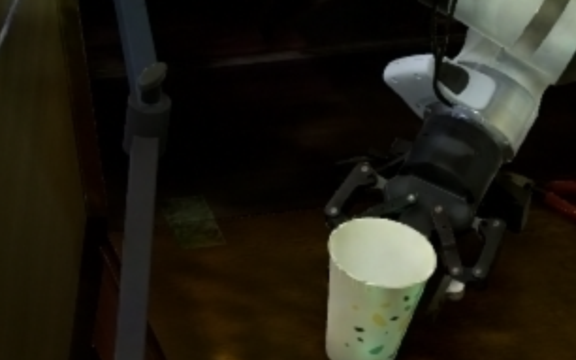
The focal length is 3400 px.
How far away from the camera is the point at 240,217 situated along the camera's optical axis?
297.8 cm

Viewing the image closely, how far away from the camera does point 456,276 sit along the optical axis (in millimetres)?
2843

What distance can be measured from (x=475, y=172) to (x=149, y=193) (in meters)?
0.501

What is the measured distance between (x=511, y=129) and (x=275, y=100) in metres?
0.311

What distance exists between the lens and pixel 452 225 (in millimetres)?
2868

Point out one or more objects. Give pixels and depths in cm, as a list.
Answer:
- paper cup (381,308): 278.0 cm
- red pliers (543,193): 305.6 cm

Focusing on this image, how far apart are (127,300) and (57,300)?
69.3cm

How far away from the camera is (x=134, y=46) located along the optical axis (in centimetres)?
255.4

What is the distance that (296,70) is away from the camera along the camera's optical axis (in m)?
3.172

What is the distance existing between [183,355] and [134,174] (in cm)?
39.4

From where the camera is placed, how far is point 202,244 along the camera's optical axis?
9.651ft

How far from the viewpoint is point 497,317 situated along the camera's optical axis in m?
2.925

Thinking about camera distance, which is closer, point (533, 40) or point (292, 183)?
point (533, 40)

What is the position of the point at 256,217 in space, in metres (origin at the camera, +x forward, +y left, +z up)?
(2.982, 0.027, -0.033)

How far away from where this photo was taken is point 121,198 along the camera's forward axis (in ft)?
9.765

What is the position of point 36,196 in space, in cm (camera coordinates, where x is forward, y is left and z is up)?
(305.3, 22.6, -1.5)
